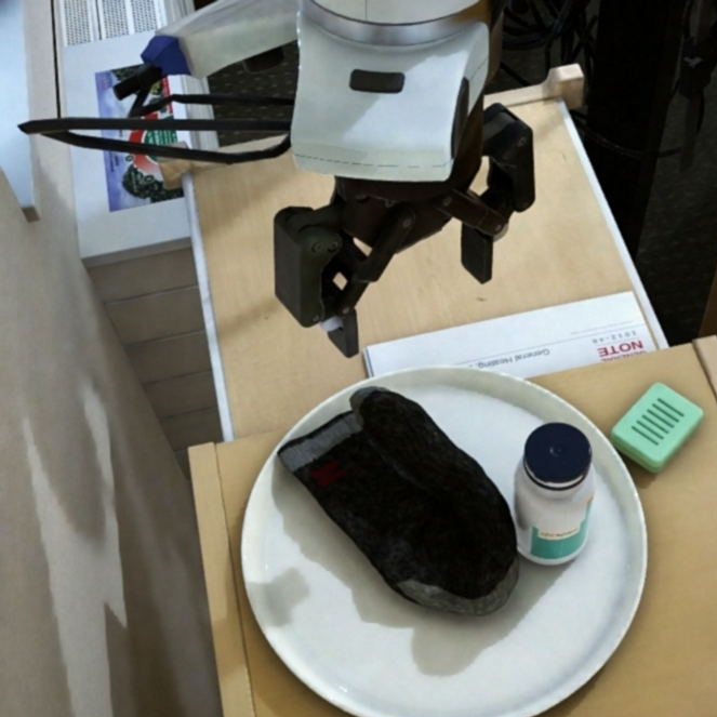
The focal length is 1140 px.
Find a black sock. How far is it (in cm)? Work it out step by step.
Position in the image: (448, 499)
Edge pixels: (362, 552), (471, 457)
Size in pixels = sqrt((471 - 362)^2 + (552 - 457)^2) = 145 px
Physical size ≈ 9.4 cm
Depth = focal length * physical size / size in pixels = 1140 * 9.4 / 145 = 73.9 cm
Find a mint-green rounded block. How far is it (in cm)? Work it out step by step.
Position in the image: (659, 436)
Edge pixels: (629, 457), (683, 396)
Size in pixels = sqrt((683 - 629)^2 + (457 - 396)^2) = 81 px
Physical size ≈ 5.8 cm
Depth = focal length * physical size / size in pixels = 1140 * 5.8 / 81 = 81.6 cm
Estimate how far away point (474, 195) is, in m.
0.611
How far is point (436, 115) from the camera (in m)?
0.442
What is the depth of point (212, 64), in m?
0.520
